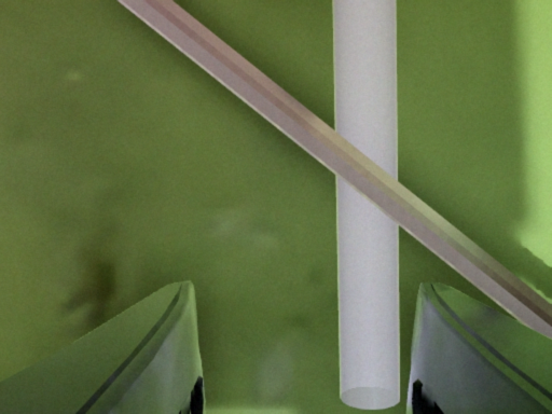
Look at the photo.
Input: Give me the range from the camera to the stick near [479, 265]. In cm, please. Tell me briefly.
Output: Looks like 7.0 centimeters.
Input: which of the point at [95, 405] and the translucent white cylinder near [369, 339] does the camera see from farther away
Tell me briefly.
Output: Farther: the translucent white cylinder near [369, 339]
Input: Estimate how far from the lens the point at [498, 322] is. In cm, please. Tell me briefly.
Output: Close to 6.3 centimeters.
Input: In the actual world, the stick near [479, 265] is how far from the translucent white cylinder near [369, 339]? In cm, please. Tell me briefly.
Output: Roughly 1.5 centimeters in a straight line.
